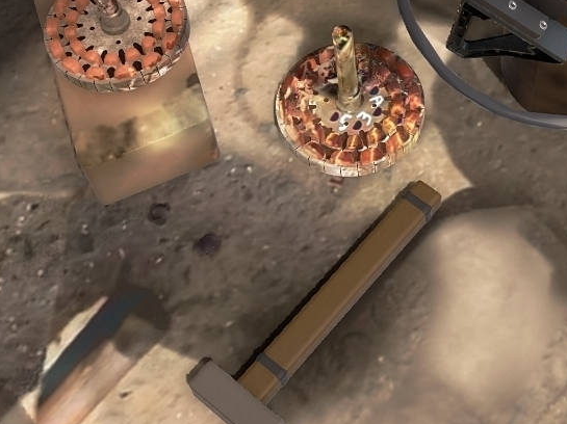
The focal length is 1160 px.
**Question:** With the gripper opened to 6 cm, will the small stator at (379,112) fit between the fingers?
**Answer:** no

